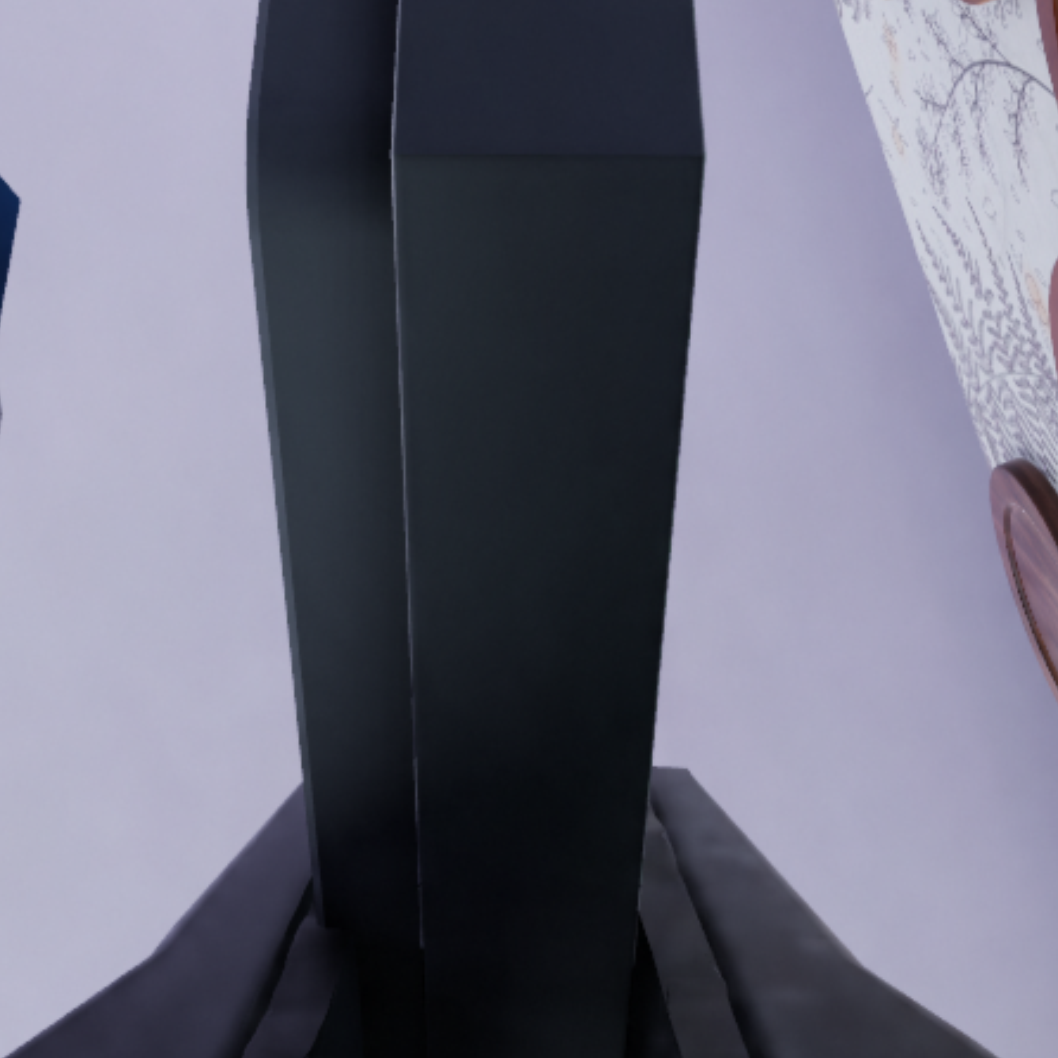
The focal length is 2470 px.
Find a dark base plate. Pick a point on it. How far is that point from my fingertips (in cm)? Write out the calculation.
Where the fingertips would meet: pixel (489, 725), depth ≈ 14.0 cm
Dark base plate: pixel (428, 143), depth ≈ 7.3 cm
Ahead = object depth - fingertip depth = 7.3 - 14.0 = -6.7 cm
Right of the fingertips ≈ -0.1 cm
Down from the fingertips ≈ -2.5 cm
Total distance = √(ahead² + right² + down²) = √((-6.7)² + (-0.1)² + (-2.5)²) = 7.2 cm
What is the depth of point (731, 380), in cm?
78.5
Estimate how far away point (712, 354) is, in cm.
78.4
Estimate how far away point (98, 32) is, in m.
0.764
